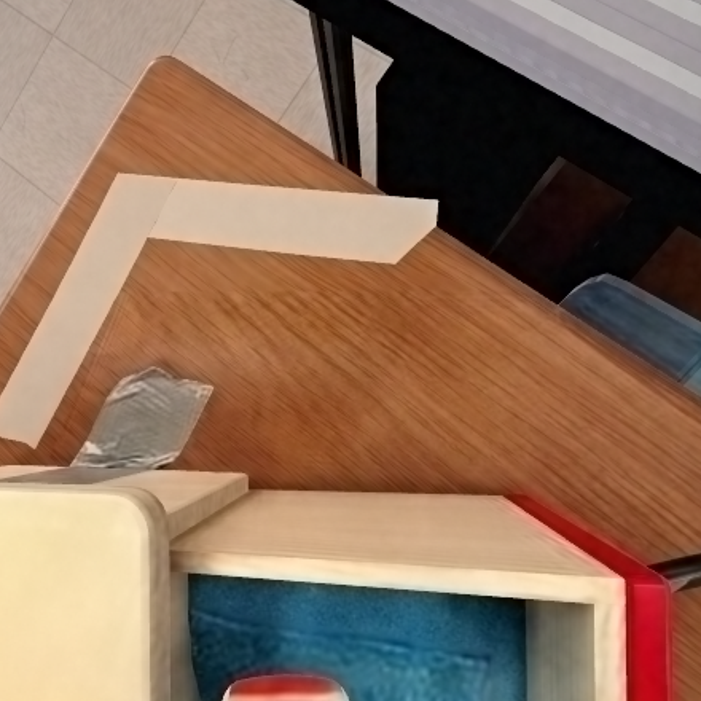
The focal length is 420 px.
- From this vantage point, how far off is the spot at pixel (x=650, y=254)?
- 64.8 cm
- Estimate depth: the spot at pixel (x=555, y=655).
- 10.5 cm
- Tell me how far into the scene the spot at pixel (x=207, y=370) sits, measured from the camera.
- 18.8 cm
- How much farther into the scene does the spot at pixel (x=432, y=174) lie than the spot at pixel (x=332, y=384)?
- 29.1 cm
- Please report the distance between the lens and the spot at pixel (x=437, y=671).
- 11.9 cm
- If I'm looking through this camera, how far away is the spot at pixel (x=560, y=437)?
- 17.7 cm
